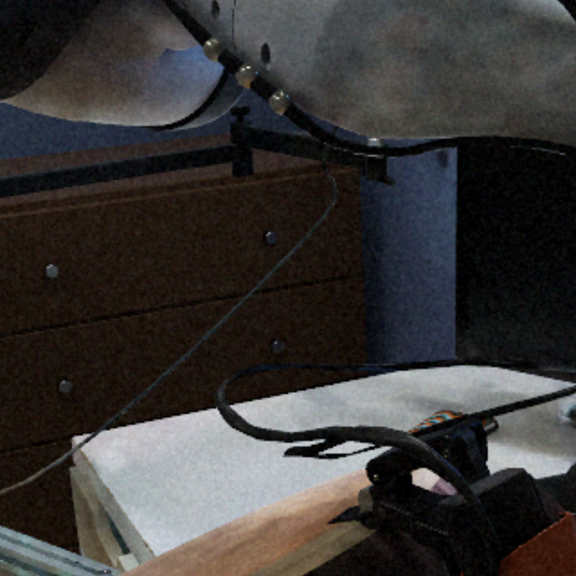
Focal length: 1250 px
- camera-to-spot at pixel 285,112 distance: 0.57 m
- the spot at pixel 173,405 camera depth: 2.29 m
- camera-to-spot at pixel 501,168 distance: 1.32 m
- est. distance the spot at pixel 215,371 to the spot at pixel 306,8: 1.79 m
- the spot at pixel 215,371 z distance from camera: 2.30 m
